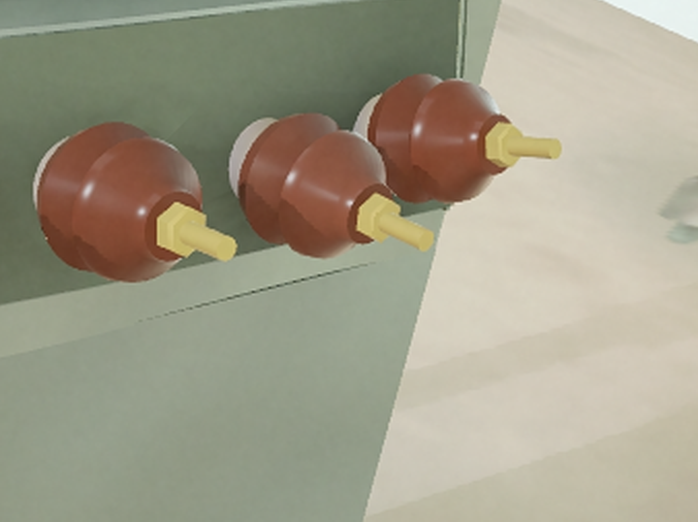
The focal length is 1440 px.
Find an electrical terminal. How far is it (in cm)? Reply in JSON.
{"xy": [327, 197], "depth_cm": 66.2}
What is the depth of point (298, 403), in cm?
97.1
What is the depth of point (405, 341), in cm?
101.8
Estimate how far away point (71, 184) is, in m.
0.61
